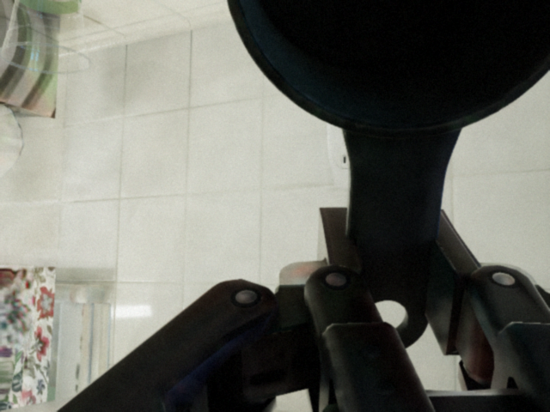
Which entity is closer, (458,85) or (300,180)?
(458,85)

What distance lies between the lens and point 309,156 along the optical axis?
734mm

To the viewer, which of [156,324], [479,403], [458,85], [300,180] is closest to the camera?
[479,403]

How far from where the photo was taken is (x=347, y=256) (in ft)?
0.47

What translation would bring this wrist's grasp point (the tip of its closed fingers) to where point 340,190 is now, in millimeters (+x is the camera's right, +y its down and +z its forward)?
(44, -26, 534)

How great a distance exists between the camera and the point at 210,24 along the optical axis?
0.83 metres

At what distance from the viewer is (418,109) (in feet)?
0.49

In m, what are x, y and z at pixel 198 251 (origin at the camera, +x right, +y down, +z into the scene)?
(-0.094, 0.057, 0.796)

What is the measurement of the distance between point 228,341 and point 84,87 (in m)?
0.88

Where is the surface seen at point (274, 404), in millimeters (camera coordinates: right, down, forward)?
(0, 40, 132)

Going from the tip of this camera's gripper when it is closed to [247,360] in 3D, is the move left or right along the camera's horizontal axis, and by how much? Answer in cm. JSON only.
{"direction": "left", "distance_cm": 3.3}

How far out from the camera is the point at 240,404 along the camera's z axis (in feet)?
0.42

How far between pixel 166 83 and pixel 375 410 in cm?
80.4

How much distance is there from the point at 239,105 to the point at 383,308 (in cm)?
30.2

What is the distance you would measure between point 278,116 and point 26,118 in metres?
0.45

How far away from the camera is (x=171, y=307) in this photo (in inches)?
31.80

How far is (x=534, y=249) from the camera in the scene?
60.5 centimetres

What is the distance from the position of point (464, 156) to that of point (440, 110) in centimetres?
52.4

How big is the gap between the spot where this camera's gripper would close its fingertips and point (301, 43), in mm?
62

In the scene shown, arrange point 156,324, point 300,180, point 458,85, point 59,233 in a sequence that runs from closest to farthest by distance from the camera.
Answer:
point 458,85, point 300,180, point 156,324, point 59,233

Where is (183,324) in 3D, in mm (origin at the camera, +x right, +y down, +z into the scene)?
(-16, 21, 114)

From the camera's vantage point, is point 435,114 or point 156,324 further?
point 156,324

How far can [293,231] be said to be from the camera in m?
0.73

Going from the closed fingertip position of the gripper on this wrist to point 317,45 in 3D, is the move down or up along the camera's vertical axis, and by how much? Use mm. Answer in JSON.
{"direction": "up", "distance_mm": 57}

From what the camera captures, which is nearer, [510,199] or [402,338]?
[402,338]

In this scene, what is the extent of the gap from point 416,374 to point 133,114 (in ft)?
2.70

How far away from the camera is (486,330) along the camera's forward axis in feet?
0.39
